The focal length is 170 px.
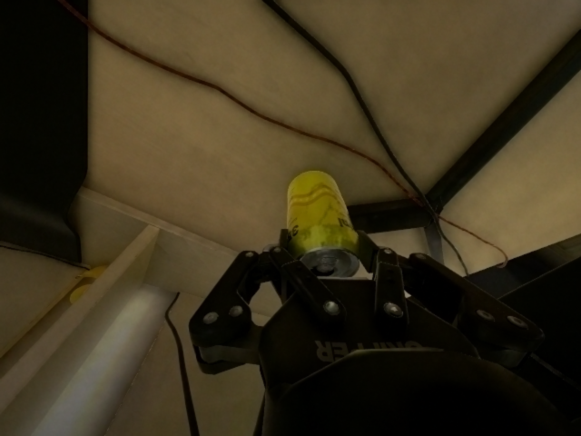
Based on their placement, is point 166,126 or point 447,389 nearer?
point 447,389

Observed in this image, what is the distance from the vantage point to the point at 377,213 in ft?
0.807

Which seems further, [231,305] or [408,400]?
[231,305]

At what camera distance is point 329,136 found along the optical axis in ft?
0.671

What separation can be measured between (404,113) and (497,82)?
0.084m

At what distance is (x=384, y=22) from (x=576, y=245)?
3.994 feet

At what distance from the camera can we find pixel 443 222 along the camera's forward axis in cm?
28.8

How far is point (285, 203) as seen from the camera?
27.1 cm

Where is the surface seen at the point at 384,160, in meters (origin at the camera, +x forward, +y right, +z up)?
(0.221, 0.123, 0.075)

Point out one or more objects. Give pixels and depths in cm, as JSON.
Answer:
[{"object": "red mouse cable", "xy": [128, 50], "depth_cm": 15.4}, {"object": "keyboard cable", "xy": [297, 28], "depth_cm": 14.3}]

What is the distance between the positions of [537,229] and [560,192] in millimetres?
82

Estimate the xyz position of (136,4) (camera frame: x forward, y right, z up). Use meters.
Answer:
(0.142, -0.129, 0.179)

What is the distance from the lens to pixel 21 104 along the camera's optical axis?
0.189 m

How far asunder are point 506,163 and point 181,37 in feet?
1.294

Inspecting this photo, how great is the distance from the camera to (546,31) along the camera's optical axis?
0.477 ft

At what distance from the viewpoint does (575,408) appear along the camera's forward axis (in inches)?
5.22

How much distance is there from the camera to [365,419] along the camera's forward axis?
0.096 feet

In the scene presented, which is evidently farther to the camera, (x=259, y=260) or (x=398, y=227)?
(x=398, y=227)
